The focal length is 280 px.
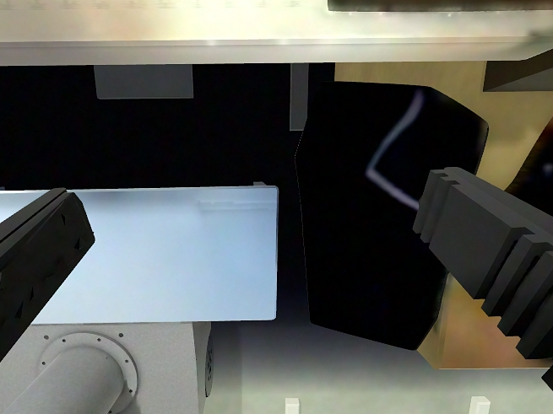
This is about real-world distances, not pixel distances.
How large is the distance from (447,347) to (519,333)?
444 mm

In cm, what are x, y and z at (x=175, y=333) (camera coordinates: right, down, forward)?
(-26.3, 32.3, 65.7)

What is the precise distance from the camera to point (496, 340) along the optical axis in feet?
1.348

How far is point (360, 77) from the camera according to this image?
72.9cm

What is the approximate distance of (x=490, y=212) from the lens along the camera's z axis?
0.052 metres

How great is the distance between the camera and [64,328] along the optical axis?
0.626m

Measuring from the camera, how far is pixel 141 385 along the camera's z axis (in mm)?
663

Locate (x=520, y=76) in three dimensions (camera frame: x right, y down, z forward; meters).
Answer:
(0.236, -0.125, 0.322)

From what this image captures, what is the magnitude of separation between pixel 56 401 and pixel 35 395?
0.047 m

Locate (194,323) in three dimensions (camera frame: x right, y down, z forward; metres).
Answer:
(-0.222, 0.307, 0.683)

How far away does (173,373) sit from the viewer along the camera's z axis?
0.668 m

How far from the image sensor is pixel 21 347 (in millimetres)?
619

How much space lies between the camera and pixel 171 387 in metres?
0.672

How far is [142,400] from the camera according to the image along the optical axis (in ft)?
2.190
